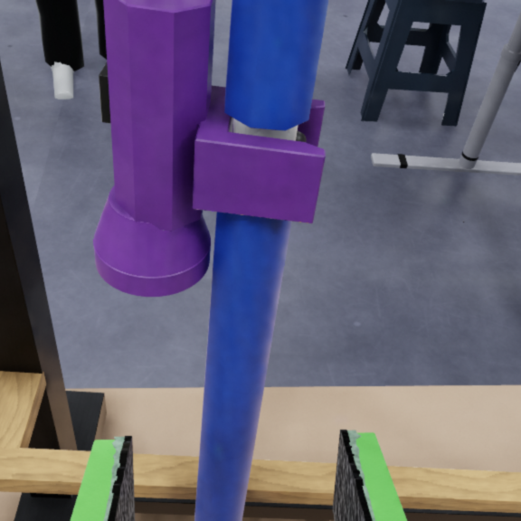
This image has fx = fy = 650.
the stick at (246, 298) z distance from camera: 14.8 centimeters
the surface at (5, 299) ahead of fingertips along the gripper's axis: 8.6 centimeters
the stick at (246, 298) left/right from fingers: 0.4 centimeters right
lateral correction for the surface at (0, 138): 6.3 centimeters left
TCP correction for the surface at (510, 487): 10.3 centimeters right, 6.7 centimeters down
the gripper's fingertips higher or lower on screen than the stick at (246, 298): lower
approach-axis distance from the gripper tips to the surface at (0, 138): 6.7 centimeters
